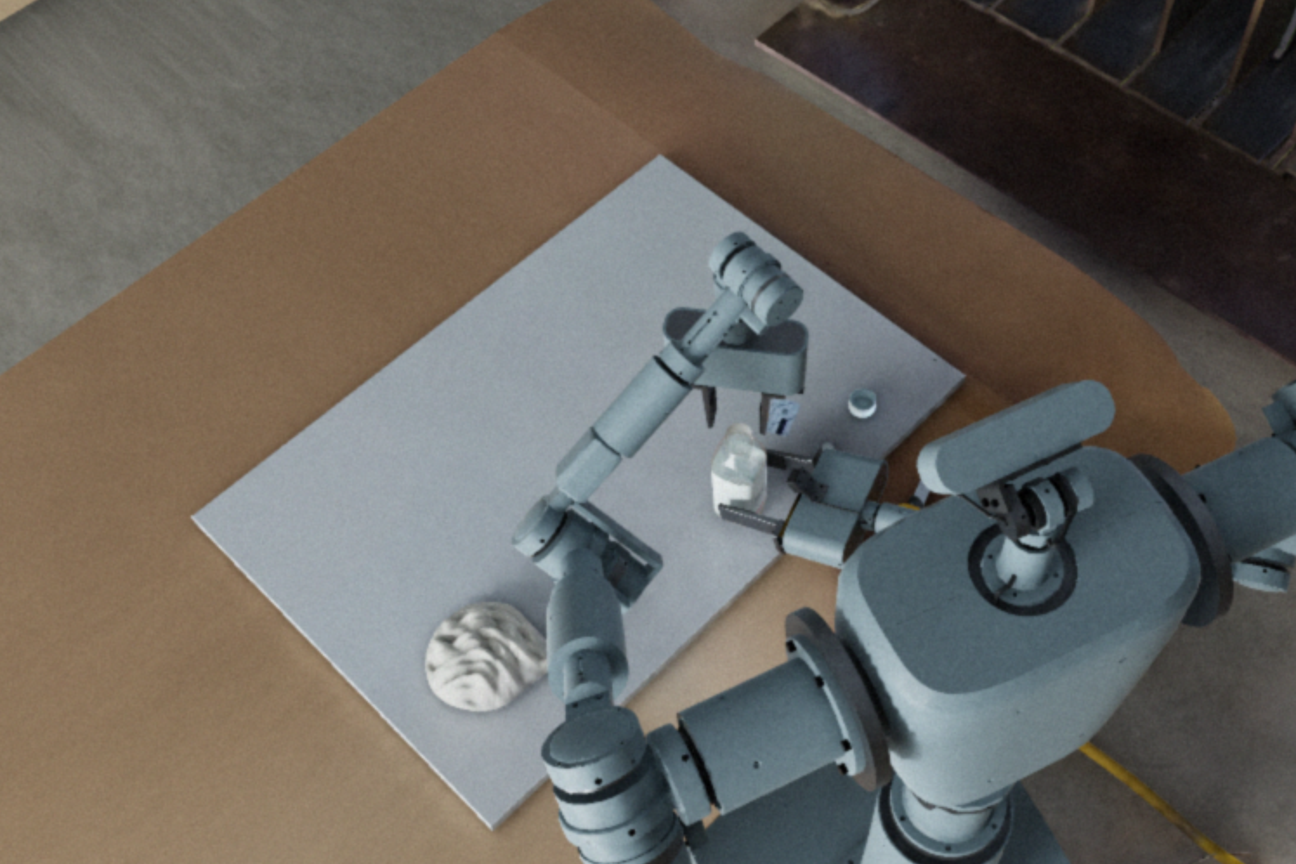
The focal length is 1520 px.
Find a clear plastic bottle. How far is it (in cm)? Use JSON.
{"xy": [738, 448], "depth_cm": 191.0}
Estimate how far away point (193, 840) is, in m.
1.855
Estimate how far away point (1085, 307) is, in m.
2.320
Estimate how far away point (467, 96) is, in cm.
251.5
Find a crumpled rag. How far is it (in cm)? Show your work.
Position in the image: (505, 651)
Edges: (436, 693), (527, 621)
Apparent size = sqrt((527 - 436)^2 + (693 - 621)^2) = 116 px
Physical size: about 14.6 cm
Depth = focal length * physical size / apparent size = 1520 * 14.6 / 116 = 191.3 cm
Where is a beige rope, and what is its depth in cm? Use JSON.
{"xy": [856, 11], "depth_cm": 363.5}
